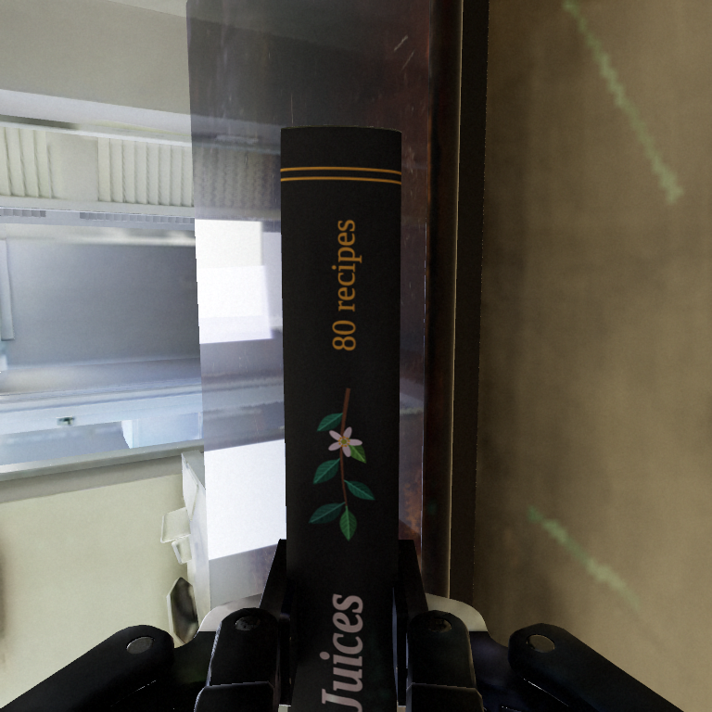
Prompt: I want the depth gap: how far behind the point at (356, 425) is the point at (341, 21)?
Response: 210 mm

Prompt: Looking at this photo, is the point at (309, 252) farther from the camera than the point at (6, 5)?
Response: no

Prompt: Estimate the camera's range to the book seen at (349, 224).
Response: 123 mm

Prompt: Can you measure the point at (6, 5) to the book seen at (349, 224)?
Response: 1415 mm

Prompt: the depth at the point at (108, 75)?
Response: 1245 mm

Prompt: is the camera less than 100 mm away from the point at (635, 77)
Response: no

